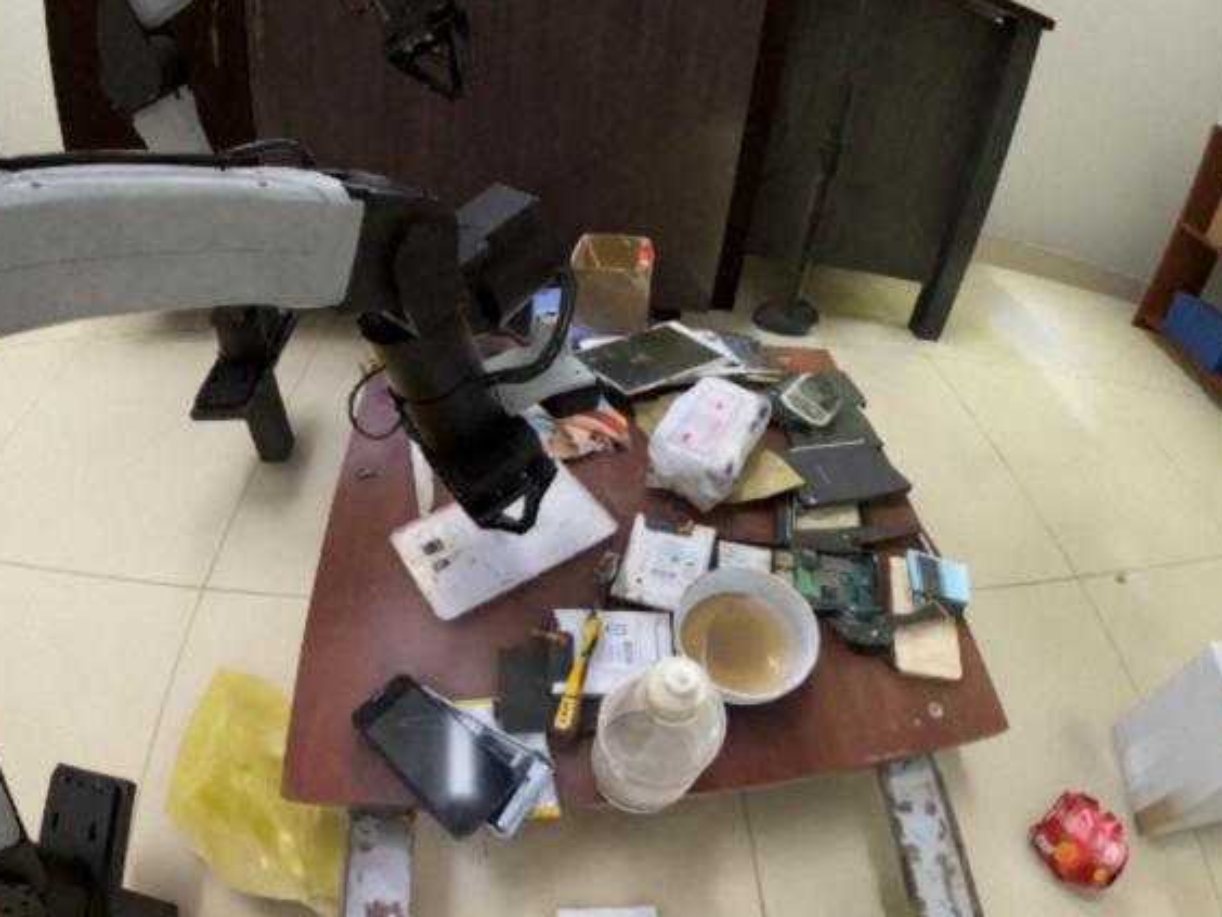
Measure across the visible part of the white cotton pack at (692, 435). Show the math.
Real span ≈ 8.5 cm
Edge pixels: (662, 420), (742, 461)
Apparent span = √((742 - 662)² + (461 - 420)²) = 90 px
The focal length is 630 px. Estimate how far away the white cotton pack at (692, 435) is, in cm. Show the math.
Depth = focal length × real span / apparent span = 630 × 8.5 / 90 = 59.5 cm
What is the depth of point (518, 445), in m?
0.392
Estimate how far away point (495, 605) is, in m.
0.490
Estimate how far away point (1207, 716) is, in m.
0.423
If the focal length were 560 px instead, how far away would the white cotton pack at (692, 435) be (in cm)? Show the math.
Depth = focal length × real span / apparent span = 560 × 8.5 / 90 = 52.9 cm
